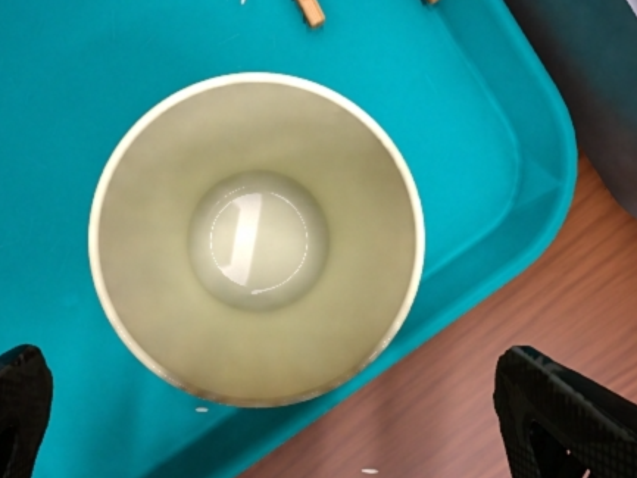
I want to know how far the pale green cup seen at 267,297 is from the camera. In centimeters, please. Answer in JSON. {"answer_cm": 19.6}
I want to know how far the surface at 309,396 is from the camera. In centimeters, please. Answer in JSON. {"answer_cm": 11.5}
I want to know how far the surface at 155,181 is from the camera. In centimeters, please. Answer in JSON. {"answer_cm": 13.7}
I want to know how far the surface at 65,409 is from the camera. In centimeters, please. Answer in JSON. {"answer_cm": 19.1}
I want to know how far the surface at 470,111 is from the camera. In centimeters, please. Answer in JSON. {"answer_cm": 21.0}
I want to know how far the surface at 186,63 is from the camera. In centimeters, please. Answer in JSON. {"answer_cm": 19.7}
